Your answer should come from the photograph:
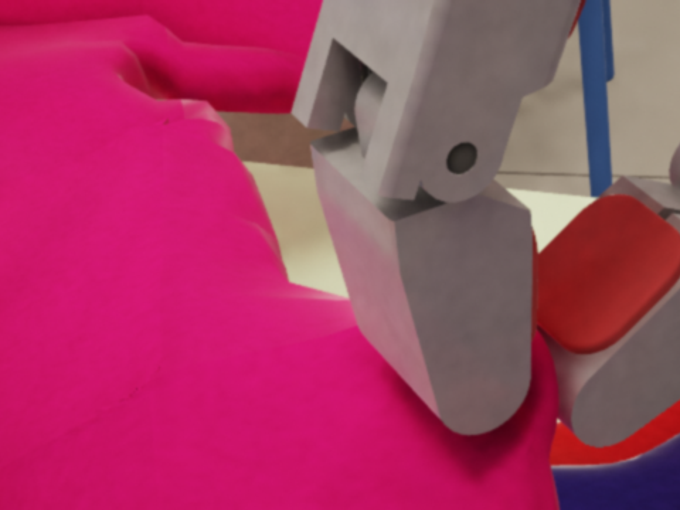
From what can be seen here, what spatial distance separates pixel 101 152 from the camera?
49.6cm

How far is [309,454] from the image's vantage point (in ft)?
1.212

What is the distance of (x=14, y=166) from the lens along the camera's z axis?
20.09 inches

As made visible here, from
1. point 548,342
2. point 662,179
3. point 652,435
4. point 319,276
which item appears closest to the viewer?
point 548,342

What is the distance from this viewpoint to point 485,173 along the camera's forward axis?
316 millimetres

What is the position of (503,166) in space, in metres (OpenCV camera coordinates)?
(0.174, -0.094, 2.009)

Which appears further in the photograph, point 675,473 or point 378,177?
point 675,473

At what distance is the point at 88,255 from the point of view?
0.454 meters

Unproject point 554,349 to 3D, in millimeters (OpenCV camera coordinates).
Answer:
(41, 18, 360)

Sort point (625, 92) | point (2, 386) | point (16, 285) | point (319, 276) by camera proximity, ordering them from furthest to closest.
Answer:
point (625, 92)
point (319, 276)
point (16, 285)
point (2, 386)

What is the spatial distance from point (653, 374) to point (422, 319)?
5.6 centimetres

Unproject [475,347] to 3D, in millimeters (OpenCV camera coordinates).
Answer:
(24, 16, 335)

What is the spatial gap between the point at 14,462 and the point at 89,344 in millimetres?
36

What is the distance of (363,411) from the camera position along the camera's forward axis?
14.61 inches

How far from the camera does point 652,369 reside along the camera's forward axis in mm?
356

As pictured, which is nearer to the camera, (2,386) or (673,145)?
(2,386)

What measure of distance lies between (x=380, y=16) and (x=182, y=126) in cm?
19.4

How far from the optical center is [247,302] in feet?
1.352

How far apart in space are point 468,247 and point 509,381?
3.2 centimetres

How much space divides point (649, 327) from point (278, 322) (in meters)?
0.087

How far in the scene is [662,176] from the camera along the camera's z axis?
77.97 inches

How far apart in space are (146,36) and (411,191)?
301 millimetres

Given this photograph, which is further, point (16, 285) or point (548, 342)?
point (16, 285)
